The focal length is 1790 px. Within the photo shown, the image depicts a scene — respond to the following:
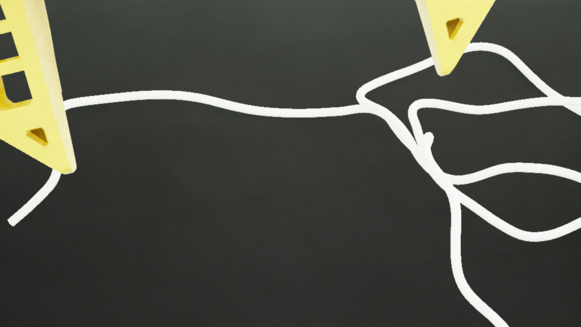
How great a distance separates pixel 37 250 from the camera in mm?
595

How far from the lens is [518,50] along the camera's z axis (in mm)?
699

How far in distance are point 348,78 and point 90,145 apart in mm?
104

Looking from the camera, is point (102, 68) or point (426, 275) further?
point (102, 68)

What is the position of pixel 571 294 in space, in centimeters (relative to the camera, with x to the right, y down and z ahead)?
(9.2, 4.3, 58.7)

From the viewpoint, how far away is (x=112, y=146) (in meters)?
0.641

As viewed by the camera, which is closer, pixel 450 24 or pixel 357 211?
pixel 450 24

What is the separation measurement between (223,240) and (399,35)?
14.3cm

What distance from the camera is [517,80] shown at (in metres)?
0.683

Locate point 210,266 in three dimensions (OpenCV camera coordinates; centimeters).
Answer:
(-2.6, 3.4, 59.2)

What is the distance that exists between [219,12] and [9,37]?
8.4 centimetres

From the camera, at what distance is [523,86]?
68.0 cm

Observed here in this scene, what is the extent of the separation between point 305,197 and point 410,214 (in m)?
0.037

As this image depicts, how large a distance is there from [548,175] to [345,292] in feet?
0.322

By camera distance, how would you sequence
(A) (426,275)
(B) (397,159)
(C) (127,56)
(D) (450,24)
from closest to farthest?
1. (D) (450,24)
2. (A) (426,275)
3. (B) (397,159)
4. (C) (127,56)

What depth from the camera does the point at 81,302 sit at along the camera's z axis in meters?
0.576

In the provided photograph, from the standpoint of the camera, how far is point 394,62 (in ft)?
2.261

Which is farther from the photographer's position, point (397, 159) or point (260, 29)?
point (260, 29)

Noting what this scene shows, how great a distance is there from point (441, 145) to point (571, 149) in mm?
47

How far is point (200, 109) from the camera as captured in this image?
26.00 inches

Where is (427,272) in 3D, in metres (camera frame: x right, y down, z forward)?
(0.045, 0.036, 0.593)

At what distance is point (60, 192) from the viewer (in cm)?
61.9

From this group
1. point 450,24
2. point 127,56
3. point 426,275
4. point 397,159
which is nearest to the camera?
point 450,24
